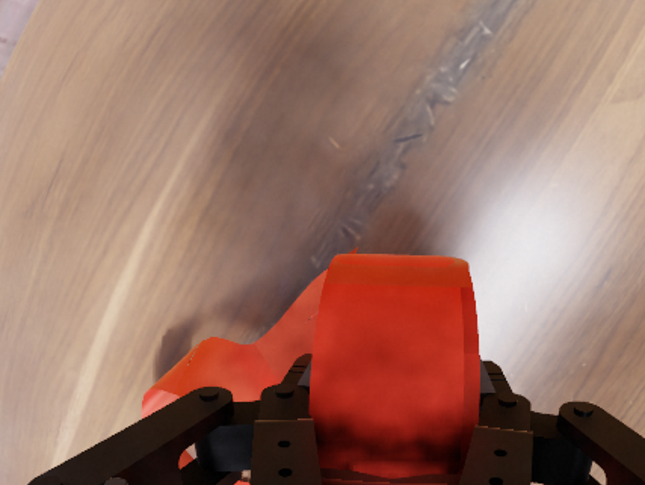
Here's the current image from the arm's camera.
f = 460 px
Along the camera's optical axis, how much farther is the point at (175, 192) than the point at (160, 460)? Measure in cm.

16.9 centimeters

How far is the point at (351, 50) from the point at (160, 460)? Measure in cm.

20.8 centimeters

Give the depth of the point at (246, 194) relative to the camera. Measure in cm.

24.8 centimeters

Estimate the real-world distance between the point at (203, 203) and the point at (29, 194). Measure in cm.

13.8 centimeters

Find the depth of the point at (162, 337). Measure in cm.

27.1 centimeters

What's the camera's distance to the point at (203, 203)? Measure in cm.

25.3 centimeters

